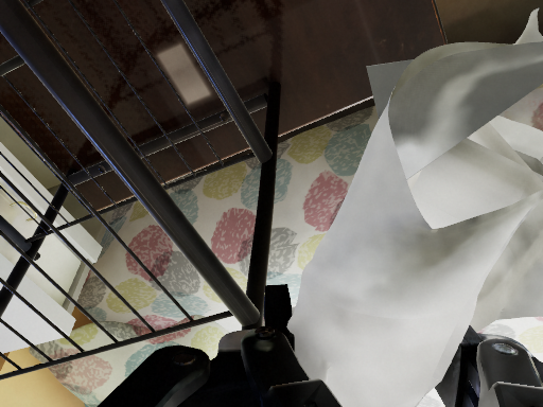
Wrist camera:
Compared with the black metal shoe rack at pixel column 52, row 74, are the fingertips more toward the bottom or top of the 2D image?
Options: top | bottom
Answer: bottom
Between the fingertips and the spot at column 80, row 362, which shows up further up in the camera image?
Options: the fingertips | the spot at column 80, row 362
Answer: the fingertips
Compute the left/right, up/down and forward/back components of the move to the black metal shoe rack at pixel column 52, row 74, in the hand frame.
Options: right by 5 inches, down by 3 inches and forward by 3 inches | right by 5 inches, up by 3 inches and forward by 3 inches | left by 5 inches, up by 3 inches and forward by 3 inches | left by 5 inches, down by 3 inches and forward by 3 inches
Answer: left by 5 inches, up by 3 inches and forward by 3 inches
